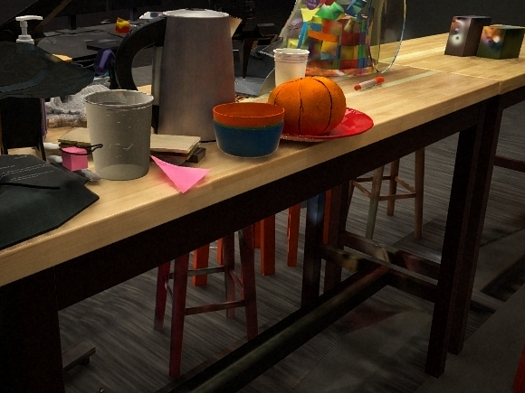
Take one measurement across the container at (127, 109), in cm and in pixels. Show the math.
True size ~ 8.8 cm
Edges: (89, 135), (151, 135)
Size in pixels = 151 - 89 = 62 px
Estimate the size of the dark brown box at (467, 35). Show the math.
True size ~ 13.9 cm
Edges: (462, 56), (473, 15)
Size in pixels = sqrt((473 - 462)**2 + (56 - 15)**2) = 42 px
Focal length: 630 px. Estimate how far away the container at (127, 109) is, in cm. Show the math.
Depth = focal length * true size / size in pixels = 630 * 8.8 / 62 = 89.4 cm
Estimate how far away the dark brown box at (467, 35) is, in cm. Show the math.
Depth = focal length * true size / size in pixels = 630 * 13.9 / 42 = 208.5 cm
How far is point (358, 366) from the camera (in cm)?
211.1
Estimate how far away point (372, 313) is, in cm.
241.4
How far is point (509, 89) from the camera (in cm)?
184.5
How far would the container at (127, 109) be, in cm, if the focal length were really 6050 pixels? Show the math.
Depth = focal length * true size / size in pixels = 6050 * 8.8 / 62 = 858.7 cm
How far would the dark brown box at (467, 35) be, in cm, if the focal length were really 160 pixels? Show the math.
Depth = focal length * true size / size in pixels = 160 * 13.9 / 42 = 53.0 cm
